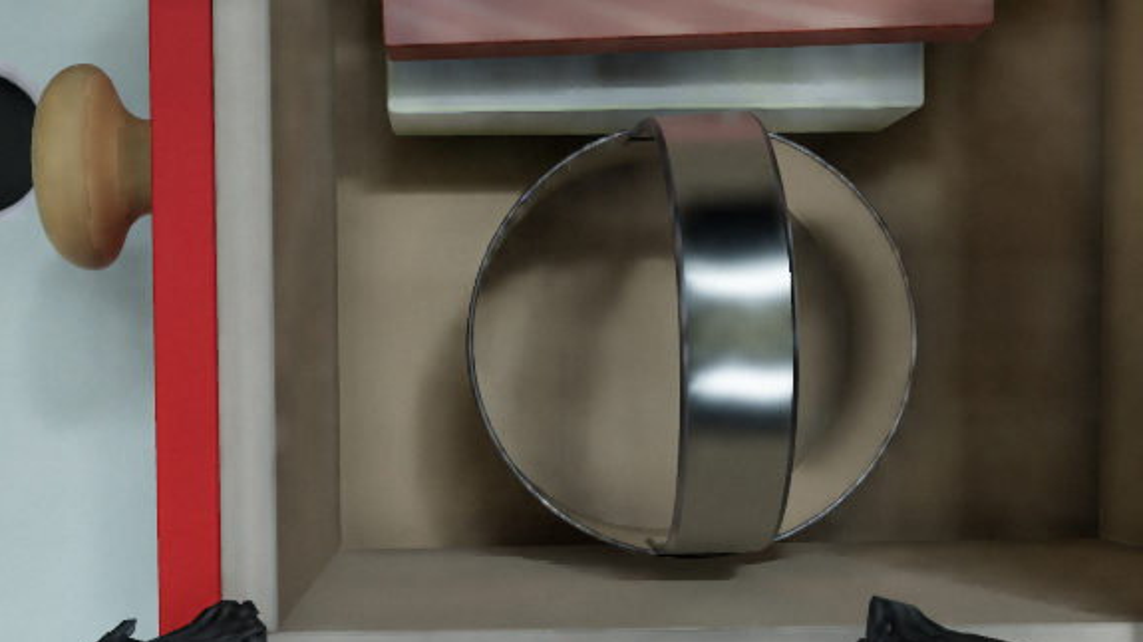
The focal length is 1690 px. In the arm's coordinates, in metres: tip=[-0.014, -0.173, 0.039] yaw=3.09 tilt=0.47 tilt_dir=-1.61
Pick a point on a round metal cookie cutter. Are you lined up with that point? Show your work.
Round metal cookie cutter: at (726, 154)
Spot straight below the gripper: (513, 525)
Offset right in the picture ≈ 0.020 m
Offset up in the picture ≈ 0.046 m
Picture right, in the arm's axes = (cos(yaw), sin(yaw)) = (cos(3.09), sin(3.09)) = (-0.999, 0.052)
Picture up, in the arm's axes = (-sin(yaw), cos(yaw)) = (-0.052, -0.999)
Move = offset right × picture right + offset up × picture up = 0.020 × (-0.999, 0.052) + 0.046 × (-0.052, -0.999) = (-0.022, -0.045) m
Goal = tip + move = (-0.014, -0.173) + (-0.022, -0.045) = (-0.036, -0.218) m
Length of the move = √((-0.022)² + (-0.045)²) = 0.050 m
Lined up (within 0.02 m)? 0.050 ≥ 0.02, so no
